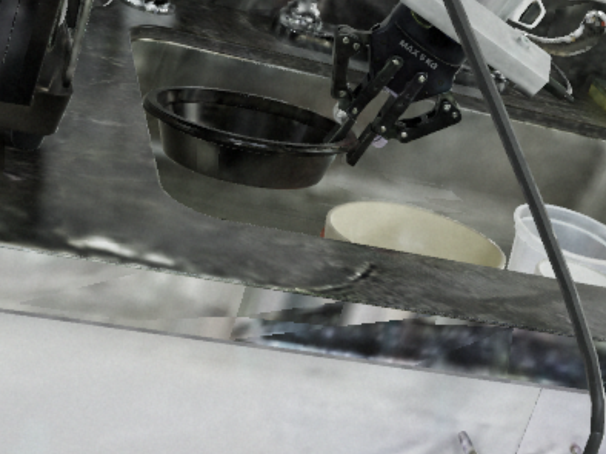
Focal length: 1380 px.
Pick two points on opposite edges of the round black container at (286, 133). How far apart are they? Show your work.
Physical size ≈ 14.6 cm
Edge pixels: (158, 121), (335, 157)
Size in pixels = √((335 - 158)² + (157 - 121)²) = 181 px
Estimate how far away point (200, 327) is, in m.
0.82
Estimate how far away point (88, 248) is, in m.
0.79
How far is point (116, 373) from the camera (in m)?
0.83
